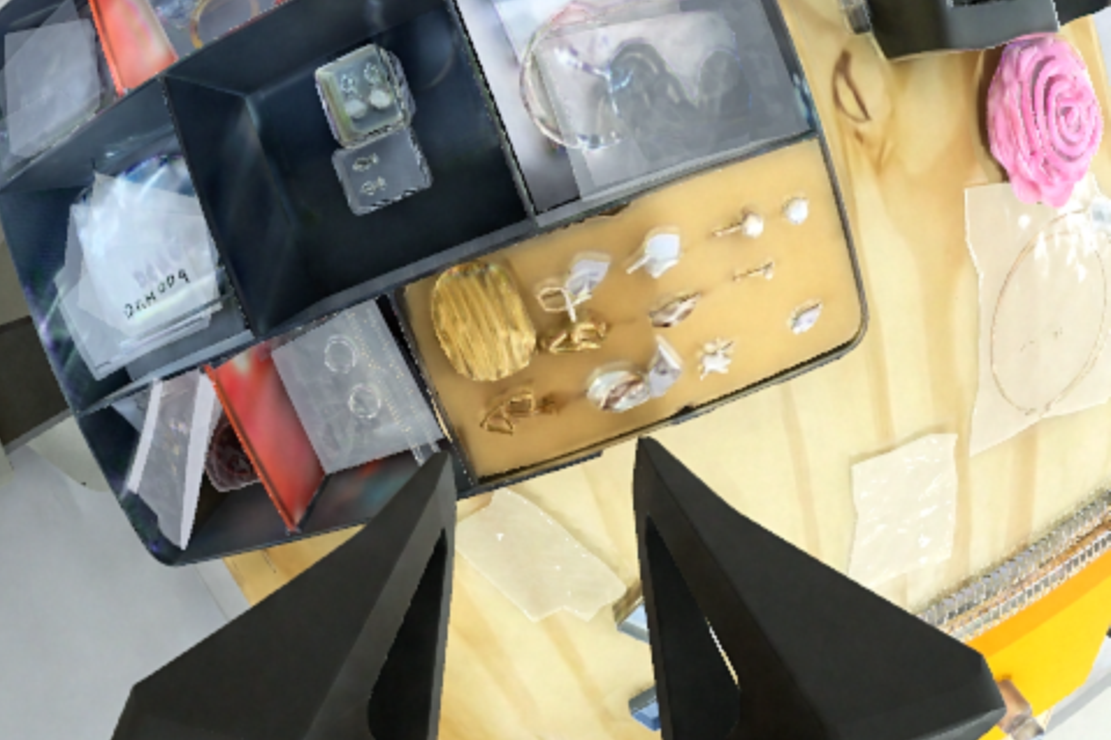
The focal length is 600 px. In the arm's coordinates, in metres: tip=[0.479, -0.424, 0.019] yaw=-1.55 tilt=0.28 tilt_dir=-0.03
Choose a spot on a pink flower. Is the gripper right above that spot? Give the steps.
Pink flower: pixel (1026, 105)
Going straight down, the gripper lands at: (539, 414)
Offset right in the picture ≈ 0.179 m
Offset up in the picture ≈ 0.086 m
Picture right, in the arm's axes = (cos(yaw), sin(yaw)) = (cos(-1.55), sin(-1.55)) = (0.021, -1.000)
Picture up, in the arm's axes = (-sin(yaw), cos(yaw)) = (1.000, 0.021)
Move = offset right · picture right + offset up · picture up = 0.179 · (0.021, -1.000) + 0.086 · (1.000, 0.021) = (0.090, -0.177) m
Goal = tip + move = (0.479, -0.424) + (0.090, -0.177) = (0.569, -0.601) m
Distance to move = √(0.090² + (-0.177)²) = 0.199 m
Lined up (within 0.02 m)? 0.199 ≥ 0.02, so no
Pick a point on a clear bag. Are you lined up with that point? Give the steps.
Clear bag: pixel (597, 61)
Going straight down, the gripper lands at: (539, 414)
Offset right in the picture ≈ 0.018 m
Offset up in the picture ≈ 0.084 m
Picture right, in the arm's axes = (cos(yaw), sin(yaw)) = (cos(-1.55), sin(-1.55)) = (0.021, -1.000)
Picture up, in the arm's axes = (-sin(yaw), cos(yaw)) = (1.000, 0.021)
Move = offset right · picture right + offset up · picture up = 0.018 · (0.021, -1.000) + 0.084 · (1.000, 0.021) = (0.084, -0.016) m
Goal = tip + move = (0.479, -0.424) + (0.084, -0.016) = (0.563, -0.440) m
Distance to move = √(0.084² + (-0.016)²) = 0.086 m
Lined up (within 0.02 m)? 0.086 ≥ 0.02, so no
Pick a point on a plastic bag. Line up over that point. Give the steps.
Plastic bag: pixel (555, 562)
Going straight down, the gripper lands at: (539, 414)
Offset right in the picture ≈ 0.005 m
Offset up in the picture ≈ -0.075 m
Picture right, in the arm's axes = (cos(yaw), sin(yaw)) = (cos(-1.55), sin(-1.55)) = (0.021, -1.000)
Picture up, in the arm's axes = (-sin(yaw), cos(yaw)) = (1.000, 0.021)
Move = offset right · picture right + offset up · picture up = 0.005 · (0.021, -1.000) + (-0.075) · (1.000, 0.021) = (-0.075, -0.007) m
Goal = tip + move = (0.479, -0.424) + (-0.075, -0.007) = (0.404, -0.431) m
Distance to move = √((-0.075)² + (-0.007)²) = 0.075 m
Lined up before moving (within 0.02 m)? 0.075 ≥ 0.02, so no
